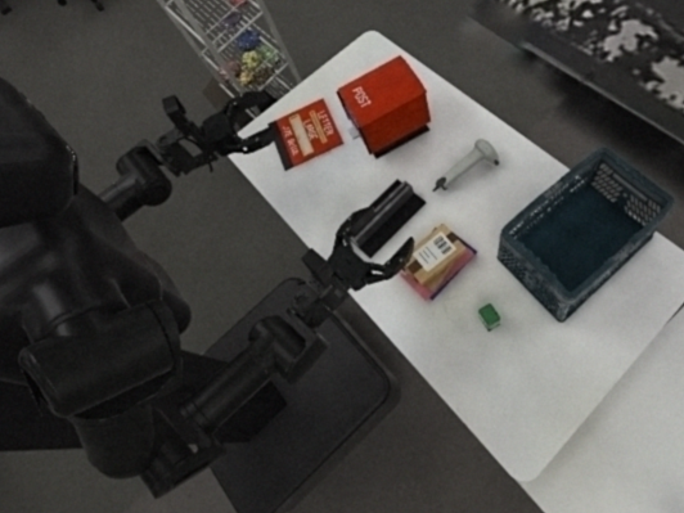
camera-to-point (415, 117) distance = 117 cm
the size guide at (289, 143) camera depth = 137 cm
3D dist the carton at (435, 247) to the mailbox at (376, 118) = 35 cm
the carton at (435, 247) camera distance = 105 cm
foreground pick, the mailbox at (376, 118) vs point (559, 23) = The mailbox at (376, 118)
measured depth of the dark teal crate at (583, 229) = 102 cm
point (207, 134) vs point (664, 126) closest = Point (207, 134)
